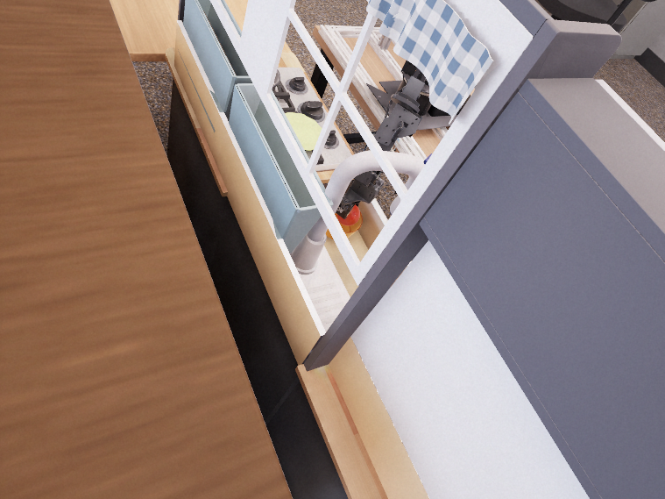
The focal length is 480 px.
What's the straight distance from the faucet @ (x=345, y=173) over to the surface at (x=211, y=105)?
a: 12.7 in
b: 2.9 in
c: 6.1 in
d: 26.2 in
a
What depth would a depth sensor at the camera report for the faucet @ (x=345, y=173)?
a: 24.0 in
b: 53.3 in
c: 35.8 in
a
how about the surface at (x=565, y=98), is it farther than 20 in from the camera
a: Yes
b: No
b
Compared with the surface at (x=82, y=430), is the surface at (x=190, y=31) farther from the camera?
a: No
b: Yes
b
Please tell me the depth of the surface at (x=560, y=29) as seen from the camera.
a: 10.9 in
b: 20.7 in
a
